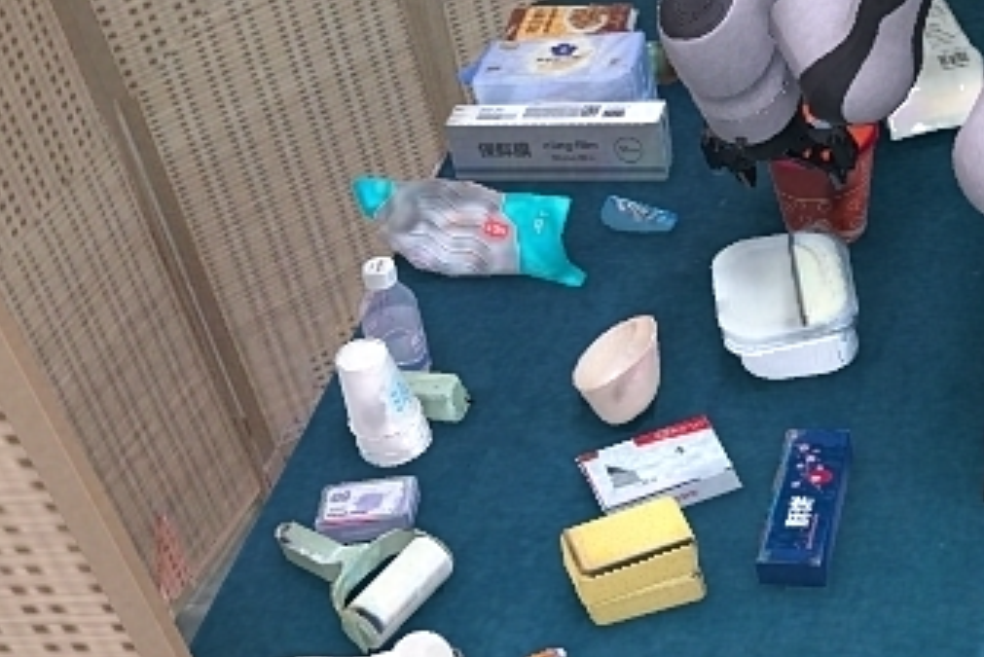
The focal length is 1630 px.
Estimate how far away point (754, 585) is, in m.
1.385
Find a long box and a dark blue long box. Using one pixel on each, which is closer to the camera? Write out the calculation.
Long box: at (635, 153), depth ≈ 186.5 cm
Dark blue long box: at (824, 486), depth ≈ 141.6 cm
Depths: 141.6 < 186.5
Closer to the camera: dark blue long box
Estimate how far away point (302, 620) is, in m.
1.458
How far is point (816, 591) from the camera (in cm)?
136.7
